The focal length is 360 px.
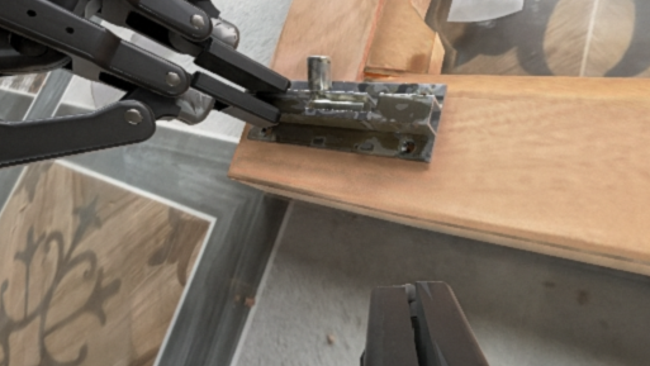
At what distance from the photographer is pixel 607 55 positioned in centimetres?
13.6

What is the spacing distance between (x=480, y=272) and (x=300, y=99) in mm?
107

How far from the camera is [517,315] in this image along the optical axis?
0.131m

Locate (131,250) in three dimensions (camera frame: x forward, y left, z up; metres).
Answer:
(0.263, 0.122, -0.043)

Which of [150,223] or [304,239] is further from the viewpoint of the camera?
[150,223]

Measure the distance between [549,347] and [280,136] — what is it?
14.1 centimetres

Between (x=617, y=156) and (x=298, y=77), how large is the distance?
0.464ft

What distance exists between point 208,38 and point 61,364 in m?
0.236

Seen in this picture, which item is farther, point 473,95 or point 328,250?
point 328,250

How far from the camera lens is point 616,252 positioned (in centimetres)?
9.6

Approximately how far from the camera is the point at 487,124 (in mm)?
126

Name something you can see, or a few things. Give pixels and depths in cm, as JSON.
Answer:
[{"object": "metal tower bolt", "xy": [355, 108], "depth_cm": 14.6}]

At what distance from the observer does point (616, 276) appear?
117mm

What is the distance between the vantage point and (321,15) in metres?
0.189

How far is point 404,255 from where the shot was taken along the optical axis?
162 mm

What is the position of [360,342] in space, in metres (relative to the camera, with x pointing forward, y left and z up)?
(0.163, -0.018, -0.070)

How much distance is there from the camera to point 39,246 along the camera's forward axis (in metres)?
0.320

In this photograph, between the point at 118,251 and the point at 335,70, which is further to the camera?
the point at 118,251
